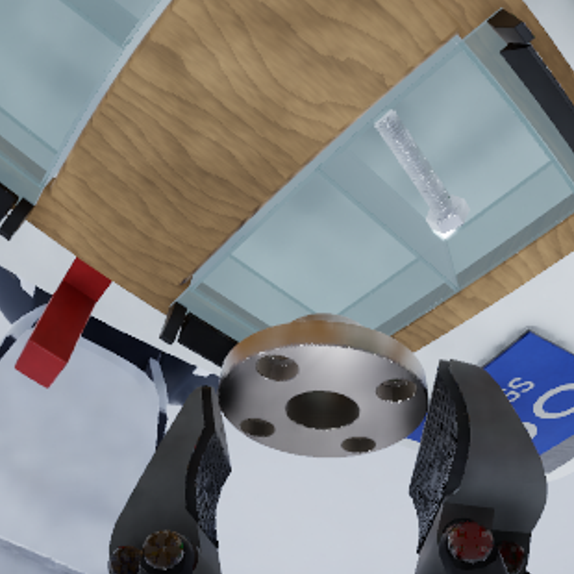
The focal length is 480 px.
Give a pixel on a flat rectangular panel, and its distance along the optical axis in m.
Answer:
[561,449], 0.366 m

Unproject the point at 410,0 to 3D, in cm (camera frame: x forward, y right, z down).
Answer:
(9.4, 2.7, -6.5)

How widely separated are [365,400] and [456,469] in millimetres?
40

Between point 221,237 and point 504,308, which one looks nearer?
point 221,237

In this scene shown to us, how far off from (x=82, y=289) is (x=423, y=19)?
0.146 meters

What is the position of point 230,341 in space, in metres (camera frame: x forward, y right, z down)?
(0.170, -0.020, 0.019)

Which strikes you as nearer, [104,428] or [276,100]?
[276,100]

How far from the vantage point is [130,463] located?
360mm

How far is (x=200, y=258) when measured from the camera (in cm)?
15.4

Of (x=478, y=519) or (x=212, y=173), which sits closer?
(x=478, y=519)

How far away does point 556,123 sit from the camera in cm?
10.1

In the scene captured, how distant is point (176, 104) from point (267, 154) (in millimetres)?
28

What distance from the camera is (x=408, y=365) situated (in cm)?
10.9

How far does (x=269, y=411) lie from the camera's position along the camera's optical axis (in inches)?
4.93

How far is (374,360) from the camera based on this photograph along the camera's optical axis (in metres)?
0.106

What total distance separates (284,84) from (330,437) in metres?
0.096

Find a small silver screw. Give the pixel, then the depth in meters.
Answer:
(393,132), 0.135 meters

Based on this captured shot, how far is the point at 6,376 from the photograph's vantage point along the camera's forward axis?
344 millimetres

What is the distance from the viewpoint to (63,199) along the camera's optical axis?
0.469ft
